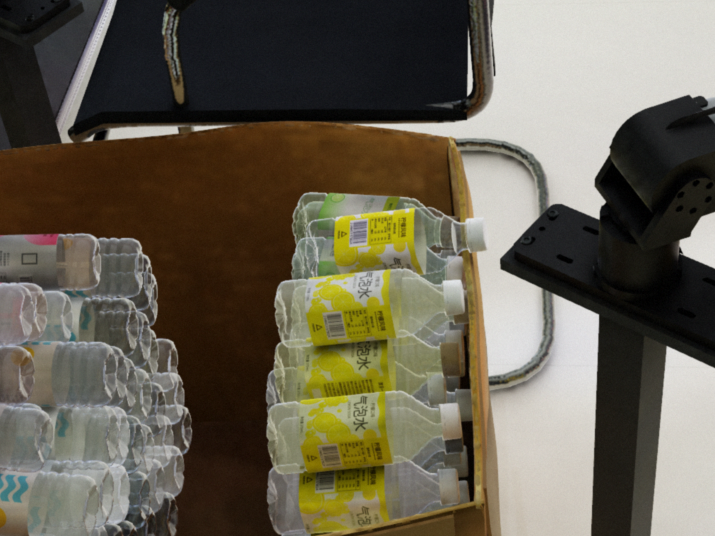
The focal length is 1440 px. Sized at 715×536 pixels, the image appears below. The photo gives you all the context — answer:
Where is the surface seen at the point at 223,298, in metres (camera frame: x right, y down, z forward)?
(-0.155, 0.035, 1.665)

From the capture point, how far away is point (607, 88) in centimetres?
222.3

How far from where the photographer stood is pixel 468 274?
1325 millimetres

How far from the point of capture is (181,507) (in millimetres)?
1716

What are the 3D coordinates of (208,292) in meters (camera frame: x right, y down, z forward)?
(-0.172, 0.028, 1.658)

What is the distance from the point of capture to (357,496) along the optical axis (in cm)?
125.6

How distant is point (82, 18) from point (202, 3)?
0.687 metres

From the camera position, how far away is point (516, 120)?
2.187 metres

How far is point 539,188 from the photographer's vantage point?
2.047 metres

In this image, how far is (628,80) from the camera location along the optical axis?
2232 mm

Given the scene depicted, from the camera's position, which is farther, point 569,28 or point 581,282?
point 569,28

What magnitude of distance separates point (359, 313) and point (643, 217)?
29.9cm

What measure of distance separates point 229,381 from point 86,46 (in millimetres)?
761

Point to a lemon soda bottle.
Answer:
(333,419)

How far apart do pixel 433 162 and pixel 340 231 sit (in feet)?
0.634

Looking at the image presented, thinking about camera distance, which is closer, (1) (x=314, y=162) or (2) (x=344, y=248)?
(2) (x=344, y=248)

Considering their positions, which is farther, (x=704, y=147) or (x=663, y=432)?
(x=663, y=432)

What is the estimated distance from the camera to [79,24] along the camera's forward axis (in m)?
2.322
